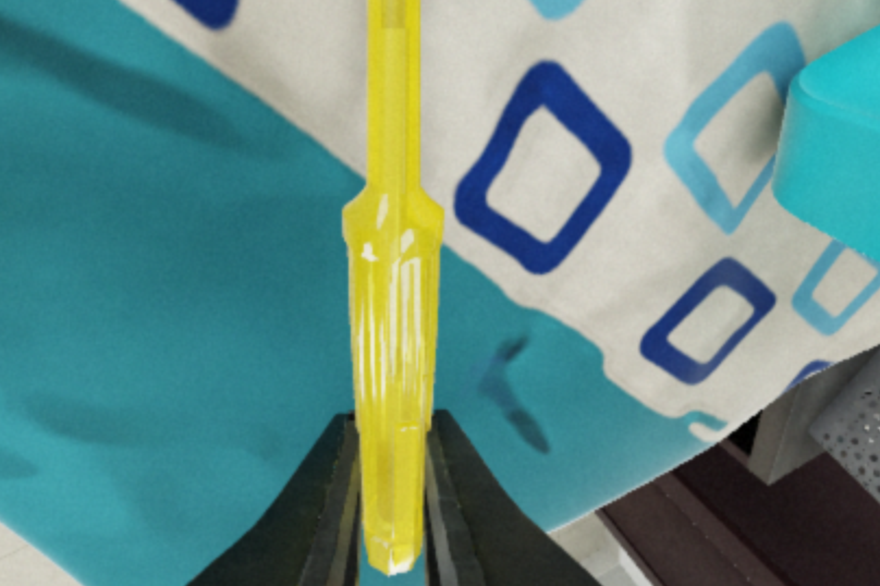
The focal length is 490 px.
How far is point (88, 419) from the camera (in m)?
0.12
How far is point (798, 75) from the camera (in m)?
0.12
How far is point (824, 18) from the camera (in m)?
0.12
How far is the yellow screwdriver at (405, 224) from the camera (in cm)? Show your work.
True span: about 1.3 cm
Opposite edges: (342, 224), (443, 224)
Span in the image = 443 - 342 = 101 px
Depth = focal length * true span / span in the image = 490 * 1.3 / 101 = 6.3 cm
